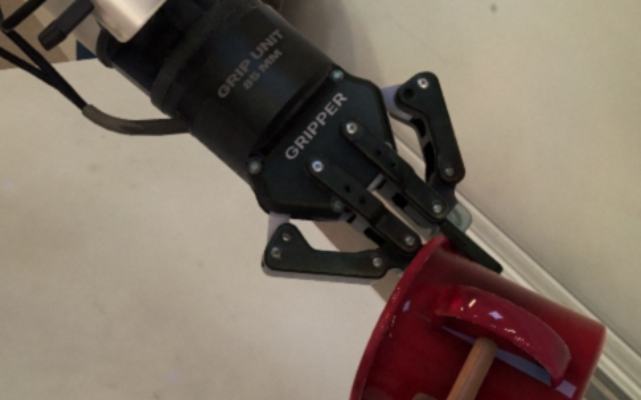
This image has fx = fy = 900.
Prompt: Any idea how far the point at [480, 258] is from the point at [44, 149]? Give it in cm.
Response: Straight-line distance, the point at [480, 258] to the point at [44, 149]: 65.0 cm.

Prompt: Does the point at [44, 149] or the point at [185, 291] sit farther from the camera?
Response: Of the point at [44, 149] and the point at [185, 291], the one with the larger depth is the point at [44, 149].

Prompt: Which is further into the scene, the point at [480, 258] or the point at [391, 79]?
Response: Of the point at [480, 258] and the point at [391, 79], the one farther from the camera is the point at [391, 79].

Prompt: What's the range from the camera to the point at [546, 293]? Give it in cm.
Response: Seen from the camera, the point at [546, 293] lies at a depth of 92.4 cm.

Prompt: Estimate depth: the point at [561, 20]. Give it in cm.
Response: In this image, the depth of the point at [561, 20] is roughly 86.7 cm.

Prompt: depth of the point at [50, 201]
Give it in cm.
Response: The point at [50, 201] appears at a camera distance of 89.1 cm.

